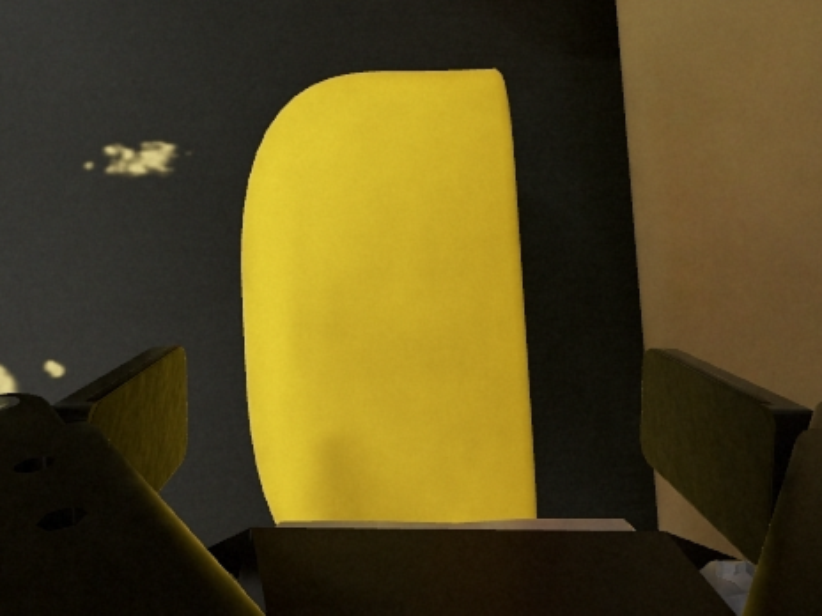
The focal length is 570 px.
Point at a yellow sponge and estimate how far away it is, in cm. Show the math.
Location: (385, 381)
Endpoints: (242, 308), (522, 290)
Apparent span = √((522 − 242)² + (308 − 290)²) = 281 px
Physical span ≈ 7.9 cm
Depth = focal length × physical span / apparent span = 570 × 7.9 / 281 = 16.0 cm
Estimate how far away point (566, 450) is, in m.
0.24
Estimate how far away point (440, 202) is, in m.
0.16
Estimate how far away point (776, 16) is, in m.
0.18
